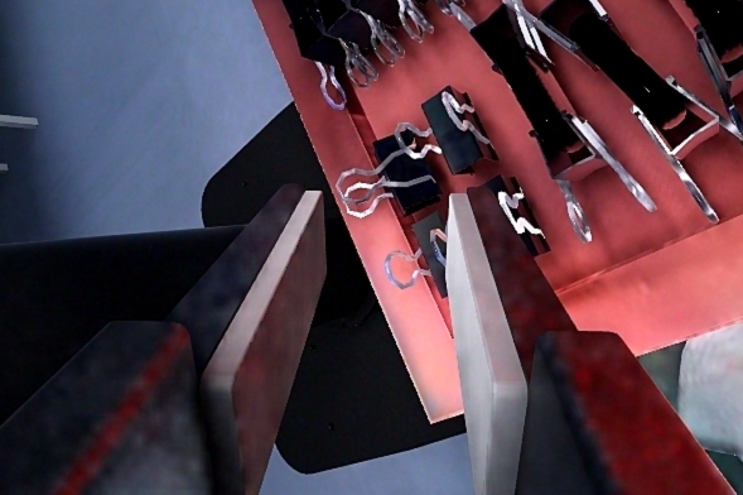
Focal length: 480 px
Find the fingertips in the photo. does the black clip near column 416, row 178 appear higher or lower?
Higher

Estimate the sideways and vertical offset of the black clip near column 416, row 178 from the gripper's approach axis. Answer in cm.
Right by 0.8cm; down by 2.6cm

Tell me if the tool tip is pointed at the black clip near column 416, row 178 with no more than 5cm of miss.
Yes

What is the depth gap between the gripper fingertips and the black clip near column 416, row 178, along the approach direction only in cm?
About 10.6cm

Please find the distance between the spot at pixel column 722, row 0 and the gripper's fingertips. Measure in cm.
About 10.9cm

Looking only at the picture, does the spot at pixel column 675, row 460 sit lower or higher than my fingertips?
Lower

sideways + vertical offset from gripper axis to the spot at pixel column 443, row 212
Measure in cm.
Right by 1.9cm; down by 3.8cm

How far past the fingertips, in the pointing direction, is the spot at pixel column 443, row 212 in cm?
About 9.8cm

